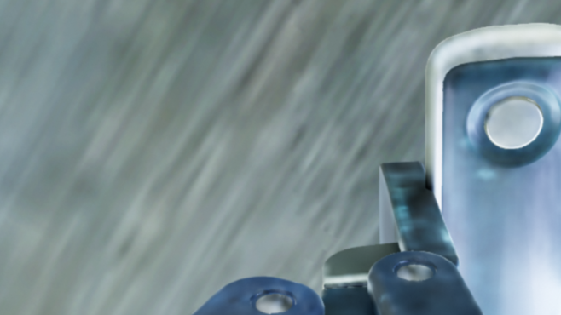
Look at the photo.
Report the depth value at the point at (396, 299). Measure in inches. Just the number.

4.6

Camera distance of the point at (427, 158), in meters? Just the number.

0.150

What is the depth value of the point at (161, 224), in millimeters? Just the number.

276

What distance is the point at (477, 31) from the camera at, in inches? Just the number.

5.5

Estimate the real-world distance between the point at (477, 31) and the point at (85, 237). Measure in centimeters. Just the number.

16.7

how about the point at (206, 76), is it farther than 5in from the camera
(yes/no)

Yes

